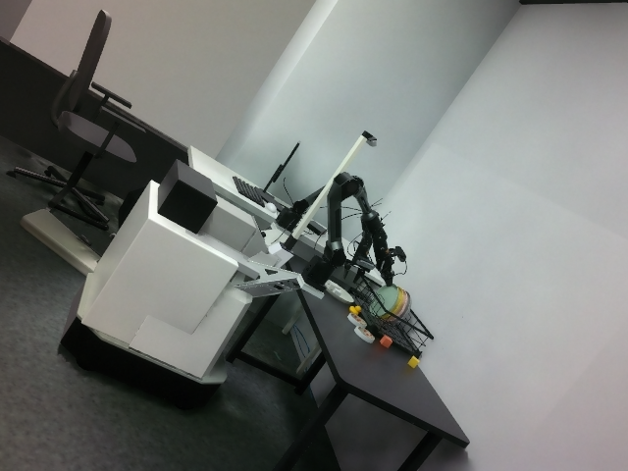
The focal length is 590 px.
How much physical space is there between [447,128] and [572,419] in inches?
80.97

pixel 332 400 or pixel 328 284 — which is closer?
pixel 332 400

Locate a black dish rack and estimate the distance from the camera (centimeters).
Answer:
(428, 333), 271.6 centimeters

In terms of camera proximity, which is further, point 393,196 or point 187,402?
point 393,196

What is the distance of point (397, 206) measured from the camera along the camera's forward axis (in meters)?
3.580

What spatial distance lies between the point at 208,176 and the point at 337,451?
4.871 feet

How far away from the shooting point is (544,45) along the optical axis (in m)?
3.119

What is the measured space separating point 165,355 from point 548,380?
139.6cm

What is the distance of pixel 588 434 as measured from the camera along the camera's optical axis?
1.831m

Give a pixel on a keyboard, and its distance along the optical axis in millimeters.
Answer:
[254, 192], 3176 millimeters

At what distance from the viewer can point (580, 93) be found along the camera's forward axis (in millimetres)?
2676

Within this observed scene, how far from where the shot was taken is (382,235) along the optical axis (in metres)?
2.236

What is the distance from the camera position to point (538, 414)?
2018 millimetres

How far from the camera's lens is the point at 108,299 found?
2148 millimetres

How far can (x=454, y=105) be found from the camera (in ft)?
11.857

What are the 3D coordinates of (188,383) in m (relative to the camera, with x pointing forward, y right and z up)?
(2.327, -0.492, -0.581)

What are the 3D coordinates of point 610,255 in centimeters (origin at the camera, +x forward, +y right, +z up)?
(209.4, 105.1, -7.1)

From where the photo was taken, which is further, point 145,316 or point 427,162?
point 427,162

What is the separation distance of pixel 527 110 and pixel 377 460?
6.003ft
